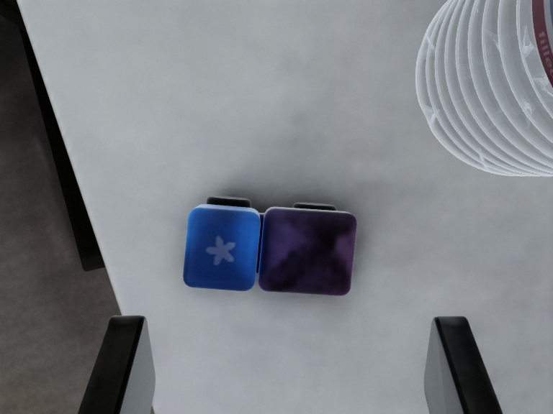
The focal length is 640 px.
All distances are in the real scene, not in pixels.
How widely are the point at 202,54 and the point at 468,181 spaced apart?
3.78 inches

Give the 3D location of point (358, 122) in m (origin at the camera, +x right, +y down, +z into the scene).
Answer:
(0.027, -0.028, 0.208)

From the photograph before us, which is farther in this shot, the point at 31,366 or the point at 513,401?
the point at 31,366

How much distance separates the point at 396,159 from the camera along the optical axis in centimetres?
20.9

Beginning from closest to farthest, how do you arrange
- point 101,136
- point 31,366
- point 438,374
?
point 438,374 < point 101,136 < point 31,366

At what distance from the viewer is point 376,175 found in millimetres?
209

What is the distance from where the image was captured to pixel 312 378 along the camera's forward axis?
0.211 m

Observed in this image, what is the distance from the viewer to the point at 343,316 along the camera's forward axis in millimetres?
210

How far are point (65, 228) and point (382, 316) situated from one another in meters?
0.812

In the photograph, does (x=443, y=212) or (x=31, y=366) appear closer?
(x=443, y=212)

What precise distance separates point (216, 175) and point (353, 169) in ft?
0.146

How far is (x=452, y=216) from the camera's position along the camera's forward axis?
210 millimetres

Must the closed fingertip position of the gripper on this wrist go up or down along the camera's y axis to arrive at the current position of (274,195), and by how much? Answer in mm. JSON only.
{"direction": "up", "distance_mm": 32}

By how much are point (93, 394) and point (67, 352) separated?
904mm

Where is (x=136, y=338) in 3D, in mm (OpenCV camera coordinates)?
(-27, 26, 125)

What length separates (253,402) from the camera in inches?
8.29

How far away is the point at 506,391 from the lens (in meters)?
0.214

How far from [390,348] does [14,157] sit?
2.783ft

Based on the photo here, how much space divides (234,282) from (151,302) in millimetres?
47

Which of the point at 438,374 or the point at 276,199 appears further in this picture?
the point at 276,199

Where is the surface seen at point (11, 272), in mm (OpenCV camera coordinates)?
(-392, 96, 945)

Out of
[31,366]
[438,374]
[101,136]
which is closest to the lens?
[438,374]

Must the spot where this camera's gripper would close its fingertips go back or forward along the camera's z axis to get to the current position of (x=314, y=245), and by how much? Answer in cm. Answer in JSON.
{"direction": "forward", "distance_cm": 3.8}

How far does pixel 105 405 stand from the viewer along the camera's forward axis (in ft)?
0.366

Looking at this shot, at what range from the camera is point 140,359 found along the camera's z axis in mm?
128

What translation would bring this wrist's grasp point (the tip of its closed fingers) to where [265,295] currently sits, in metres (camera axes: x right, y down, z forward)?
(-0.006, 0.000, 0.067)

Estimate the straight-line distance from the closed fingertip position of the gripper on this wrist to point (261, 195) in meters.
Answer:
0.073
